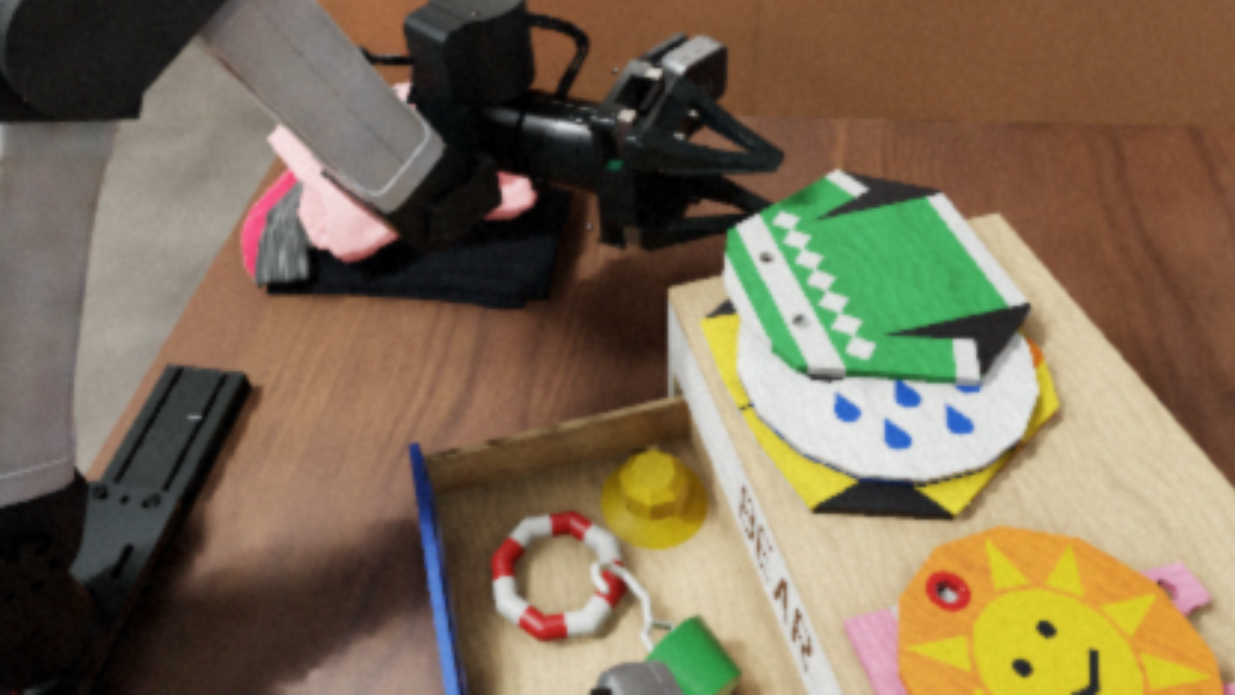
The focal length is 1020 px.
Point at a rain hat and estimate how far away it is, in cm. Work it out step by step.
Position in the image: (669, 503)
Edge pixels: (617, 466), (688, 537)
Apparent span = sqrt((688 - 617)^2 + (537 - 466)^2) = 100 px
Actual span: about 5.6 cm
Depth = focal length * actual span / apparent span = 1020 * 5.6 / 100 = 57.1 cm
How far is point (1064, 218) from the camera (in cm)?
75.7
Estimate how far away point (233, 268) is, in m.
0.820
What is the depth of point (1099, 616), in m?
0.398
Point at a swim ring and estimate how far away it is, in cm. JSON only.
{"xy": [556, 628], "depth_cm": 54.6}
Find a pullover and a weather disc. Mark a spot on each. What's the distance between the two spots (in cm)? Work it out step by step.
Pullover: pixel (862, 259), depth: about 54.1 cm
Weather disc: pixel (811, 405), depth: about 48.5 cm
Offset across the image: about 8.0 cm
Depth offset = 54.1 - 48.5 = 5.6 cm
Straight-line distance = sqrt(offset across the image^2 + depth offset^2) = sqrt(8.0^2 + 5.6^2) = 9.8 cm
